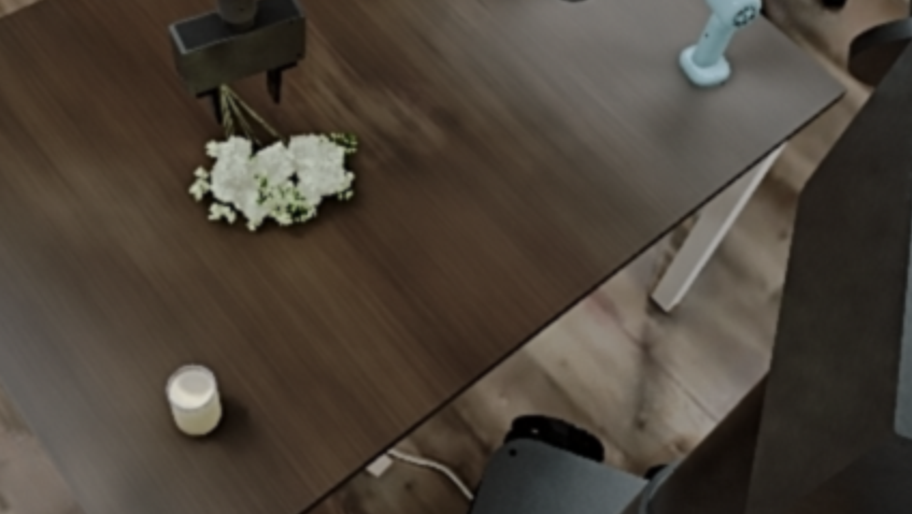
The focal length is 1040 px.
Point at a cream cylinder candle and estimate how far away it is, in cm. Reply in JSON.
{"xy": [203, 416], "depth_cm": 112.2}
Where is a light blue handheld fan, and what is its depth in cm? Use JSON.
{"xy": [704, 69], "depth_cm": 156.0}
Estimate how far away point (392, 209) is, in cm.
136.3
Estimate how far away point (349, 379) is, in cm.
122.9
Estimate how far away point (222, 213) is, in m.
1.299
